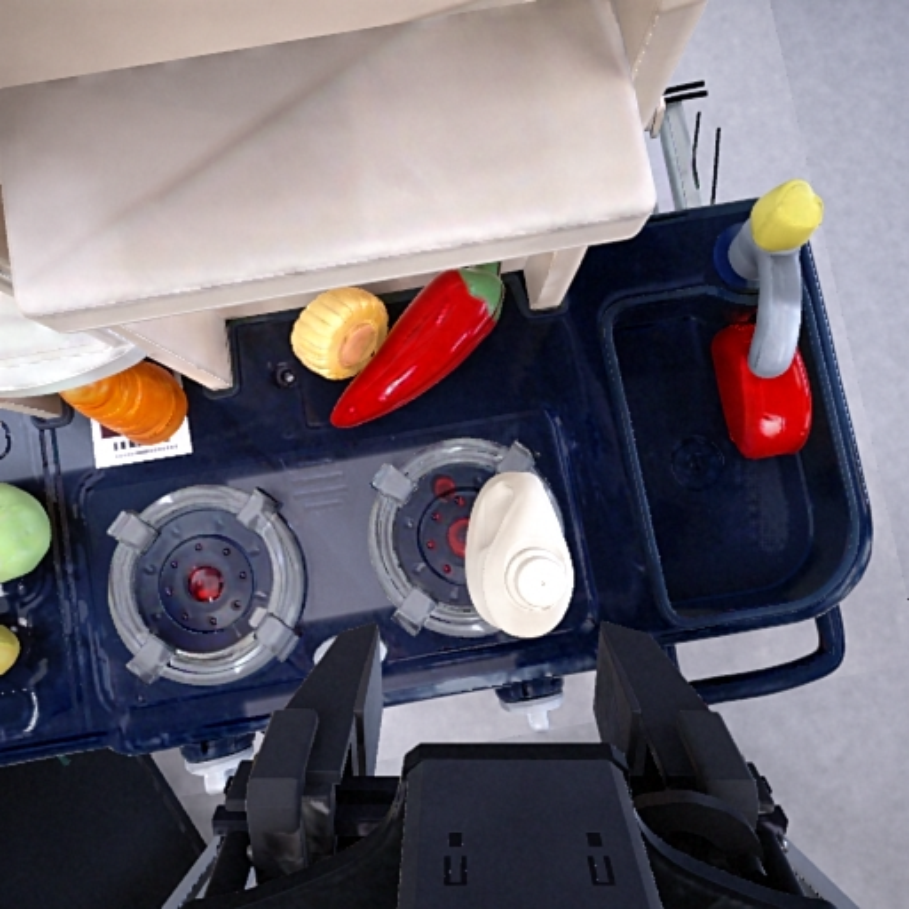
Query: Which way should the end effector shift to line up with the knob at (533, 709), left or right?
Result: right
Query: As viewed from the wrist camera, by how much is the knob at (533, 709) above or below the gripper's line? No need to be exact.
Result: down: 0.09 m
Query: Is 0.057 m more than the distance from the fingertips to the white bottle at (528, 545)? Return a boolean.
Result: true
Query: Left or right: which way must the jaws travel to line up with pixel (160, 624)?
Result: left
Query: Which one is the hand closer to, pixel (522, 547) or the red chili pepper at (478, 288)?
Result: pixel (522, 547)
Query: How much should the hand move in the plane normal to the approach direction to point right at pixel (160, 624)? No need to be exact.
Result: left: 0.13 m, down: 0.06 m
